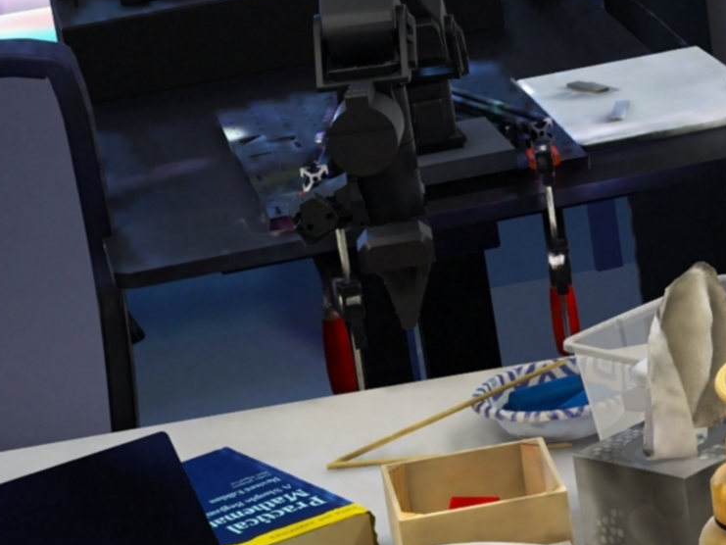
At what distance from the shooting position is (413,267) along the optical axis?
2.847 m

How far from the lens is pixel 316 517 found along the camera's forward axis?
8.828 feet

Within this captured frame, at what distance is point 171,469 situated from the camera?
2492mm

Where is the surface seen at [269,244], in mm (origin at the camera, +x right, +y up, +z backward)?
(-84, 25, -3098)

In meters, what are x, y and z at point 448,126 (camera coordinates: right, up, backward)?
(0.079, 0.135, -3.178)

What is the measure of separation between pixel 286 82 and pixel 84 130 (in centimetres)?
53.8

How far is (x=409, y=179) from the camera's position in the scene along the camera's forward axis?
2.842 metres

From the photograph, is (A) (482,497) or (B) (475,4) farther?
(B) (475,4)

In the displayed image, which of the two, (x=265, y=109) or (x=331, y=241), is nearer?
(x=331, y=241)

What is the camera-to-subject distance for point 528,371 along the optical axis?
2990mm

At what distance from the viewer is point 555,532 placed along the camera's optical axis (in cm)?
262.3

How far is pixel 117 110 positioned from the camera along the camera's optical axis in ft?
12.132

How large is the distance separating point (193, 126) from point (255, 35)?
214mm

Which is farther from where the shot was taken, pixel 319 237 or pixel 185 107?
pixel 185 107

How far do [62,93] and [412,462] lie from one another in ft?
2.096

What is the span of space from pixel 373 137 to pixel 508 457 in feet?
0.908

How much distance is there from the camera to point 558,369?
9.815 feet
